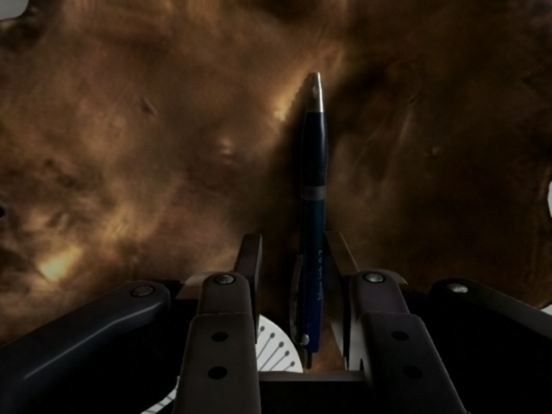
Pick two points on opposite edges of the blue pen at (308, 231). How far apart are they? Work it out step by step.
Physical size ≈ 12.9 cm
Edges: (304, 355), (314, 72)
Apparent size = √((314 − 304)² + (355 − 72)²) = 283 px
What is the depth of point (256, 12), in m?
0.124
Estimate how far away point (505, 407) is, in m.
0.083
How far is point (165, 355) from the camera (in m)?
0.087
